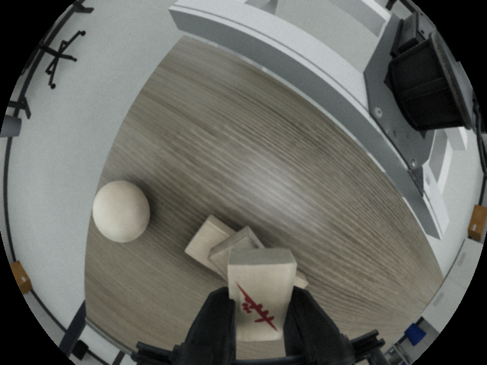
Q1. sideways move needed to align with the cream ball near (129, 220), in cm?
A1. 7.3 centimeters to the left.

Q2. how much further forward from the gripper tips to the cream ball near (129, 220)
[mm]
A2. 11 millimeters.

